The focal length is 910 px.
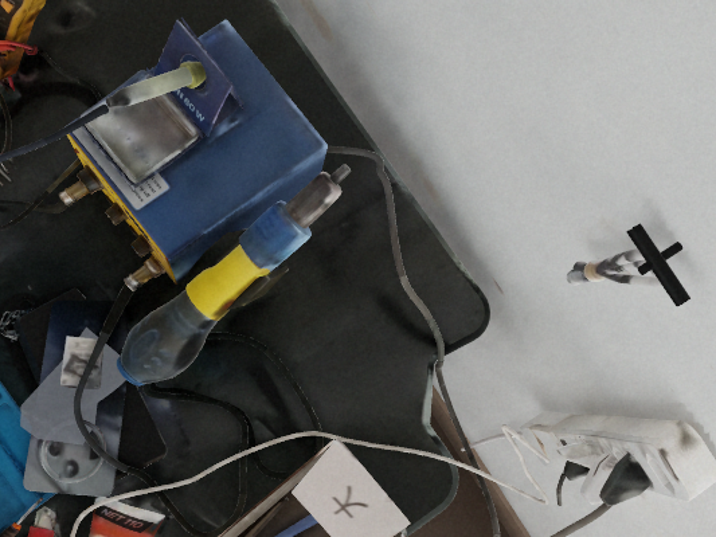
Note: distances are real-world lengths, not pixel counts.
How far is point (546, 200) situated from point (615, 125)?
6.09 inches

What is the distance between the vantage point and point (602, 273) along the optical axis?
24.28 inches

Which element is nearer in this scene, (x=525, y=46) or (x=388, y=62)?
(x=525, y=46)

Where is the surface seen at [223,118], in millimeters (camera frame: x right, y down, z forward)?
(-115, -128, 779)

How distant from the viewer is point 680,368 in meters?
0.641

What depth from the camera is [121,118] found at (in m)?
0.767

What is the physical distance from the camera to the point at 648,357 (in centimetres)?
68.0

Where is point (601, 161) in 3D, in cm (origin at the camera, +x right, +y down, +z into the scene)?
(15.6, -6.9, 58.0)

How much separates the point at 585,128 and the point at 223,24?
0.365m

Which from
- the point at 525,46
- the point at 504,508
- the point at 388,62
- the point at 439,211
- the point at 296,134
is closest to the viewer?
the point at 525,46

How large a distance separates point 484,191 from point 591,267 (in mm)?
192

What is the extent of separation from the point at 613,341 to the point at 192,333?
1.120 ft

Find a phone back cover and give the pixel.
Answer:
(73, 474)

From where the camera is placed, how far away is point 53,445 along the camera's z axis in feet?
2.664

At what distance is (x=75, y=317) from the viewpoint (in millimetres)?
834

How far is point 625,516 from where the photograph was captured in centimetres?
94.9

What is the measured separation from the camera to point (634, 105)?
0.509 meters

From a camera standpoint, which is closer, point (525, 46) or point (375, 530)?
point (525, 46)

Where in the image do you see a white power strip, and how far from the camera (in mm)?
(677, 469), 651 mm
